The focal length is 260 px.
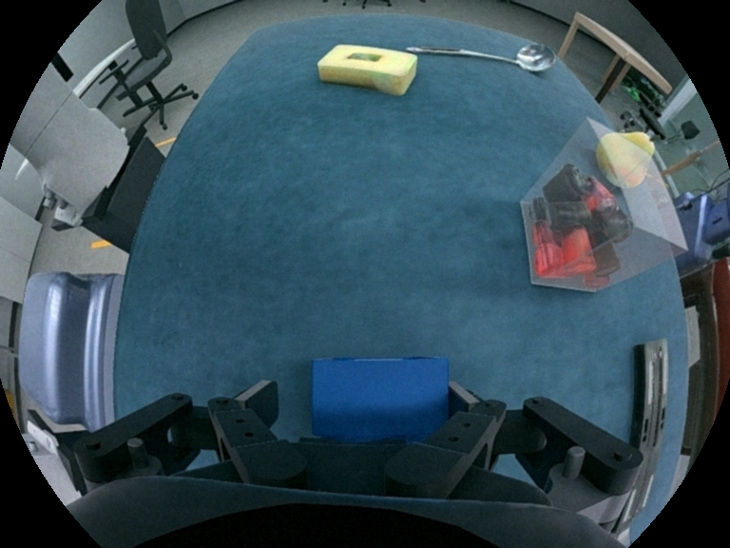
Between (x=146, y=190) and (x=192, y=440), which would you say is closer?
(x=192, y=440)

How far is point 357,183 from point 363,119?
0.089m

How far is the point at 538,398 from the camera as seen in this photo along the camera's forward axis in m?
0.075

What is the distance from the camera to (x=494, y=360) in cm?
16.9

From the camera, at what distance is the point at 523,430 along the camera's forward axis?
70 mm

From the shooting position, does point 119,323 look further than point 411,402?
Yes

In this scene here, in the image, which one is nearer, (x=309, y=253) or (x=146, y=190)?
(x=309, y=253)

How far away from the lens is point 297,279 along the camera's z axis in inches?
7.52

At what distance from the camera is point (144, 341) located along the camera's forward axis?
0.176 meters

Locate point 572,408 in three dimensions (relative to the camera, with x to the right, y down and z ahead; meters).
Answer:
(0.176, 0.114, 0.151)

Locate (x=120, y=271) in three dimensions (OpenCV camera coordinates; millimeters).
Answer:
(-1402, -14, 1033)

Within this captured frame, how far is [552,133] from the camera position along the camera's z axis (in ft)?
0.800

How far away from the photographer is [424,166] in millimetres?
221

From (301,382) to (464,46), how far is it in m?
0.551

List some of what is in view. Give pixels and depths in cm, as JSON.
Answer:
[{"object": "silver ladle", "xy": [528, 57], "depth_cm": 29.9}, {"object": "yellow sponge", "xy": [338, 65], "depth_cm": 23.8}, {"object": "clear box", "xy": [592, 225], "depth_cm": 11.3}]

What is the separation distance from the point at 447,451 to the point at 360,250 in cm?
16.4

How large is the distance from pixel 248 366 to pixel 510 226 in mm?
241

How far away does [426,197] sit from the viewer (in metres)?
0.211
